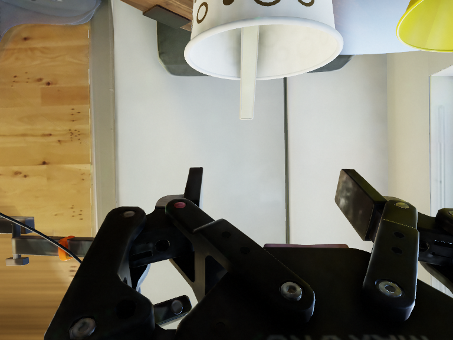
left or right of the gripper, the surface at 232,32?
=> Left.
What's the fingertip-to-target distance if the target is the spoon seen at 246,107?
=> ~67 millimeters.
Along the tool's pointing axis, how far past the tip is the surface at 412,14?
=> ~130 millimeters.
What distance is the surface at 267,51 from the robot's fingertips?
=> ~95 millimeters.
Relative to my fingertips, how far to the side is the surface at 412,14?
=> 144 millimeters to the right.
Robot self-check: advance 37 millimeters in gripper direction; still short of the surface at 232,32?
=> Yes.
